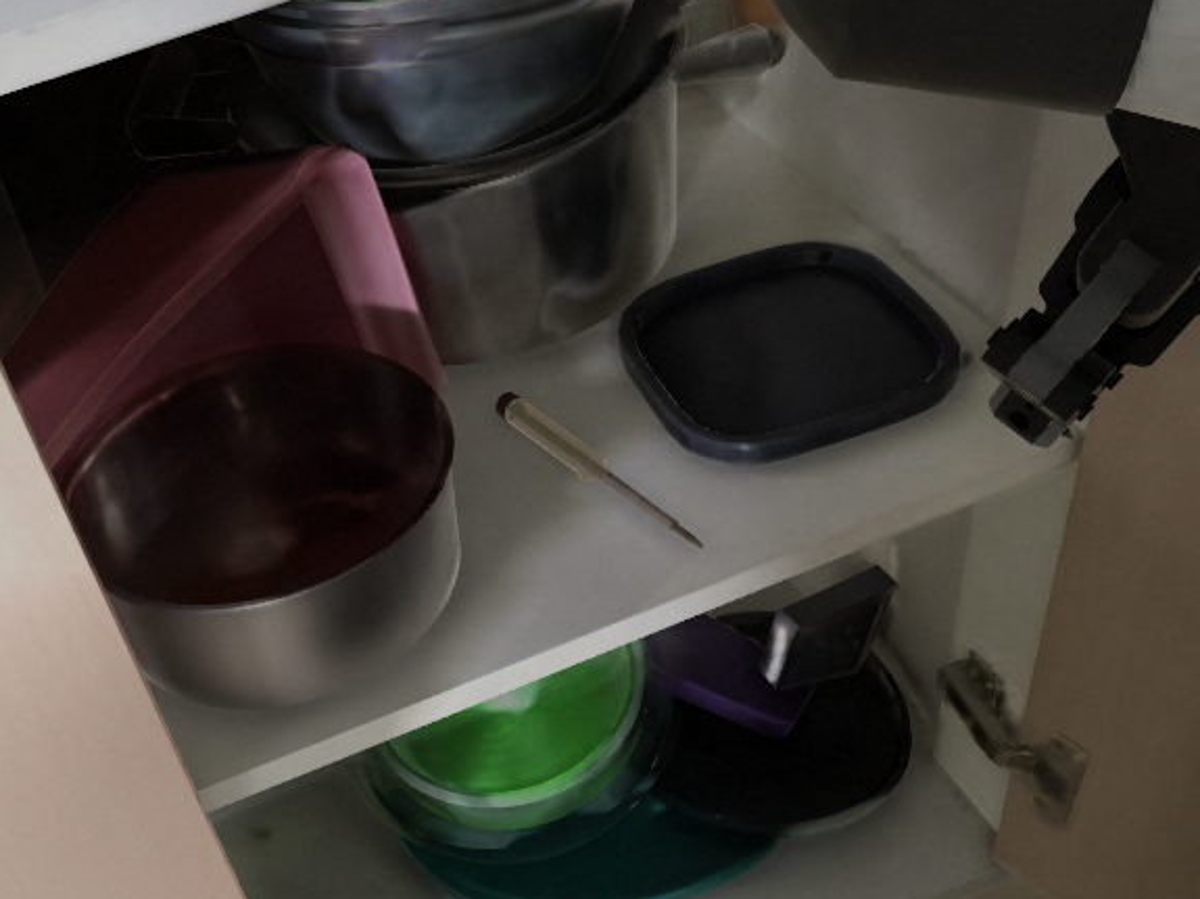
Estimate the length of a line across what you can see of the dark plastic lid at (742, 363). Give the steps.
Real size: about 13.9 cm
Endpoints: (642, 397), (928, 302)
Size in pixels = sqrt((928 - 642)^2 + (397 - 302)^2) = 301 px
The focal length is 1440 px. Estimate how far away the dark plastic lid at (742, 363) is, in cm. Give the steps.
Depth = focal length * real size / size in pixels = 1440 * 13.9 / 301 = 66.5 cm
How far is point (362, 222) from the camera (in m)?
0.592
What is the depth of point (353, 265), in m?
0.606
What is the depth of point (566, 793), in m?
0.797
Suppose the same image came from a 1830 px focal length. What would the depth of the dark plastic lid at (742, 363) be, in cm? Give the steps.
Depth = focal length * real size / size in pixels = 1830 * 13.9 / 301 = 84.5 cm
